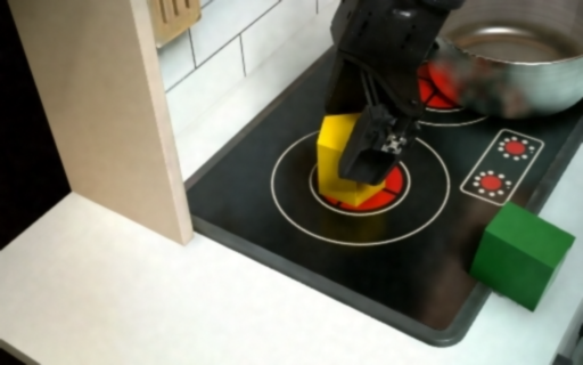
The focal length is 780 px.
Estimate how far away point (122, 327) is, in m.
0.407
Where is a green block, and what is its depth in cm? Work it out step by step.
Position in the image: (502, 260)
Endpoints: (499, 292), (539, 217)
Span in the image = sqrt((539 - 499)^2 + (292 - 217)^2) = 85 px
Physical span ≈ 4.5 cm
Distance from the camera = focal length * physical span / span in the image = 780 * 4.5 / 85 = 41.3 cm
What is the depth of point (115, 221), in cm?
46.4
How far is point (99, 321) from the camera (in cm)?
41.1
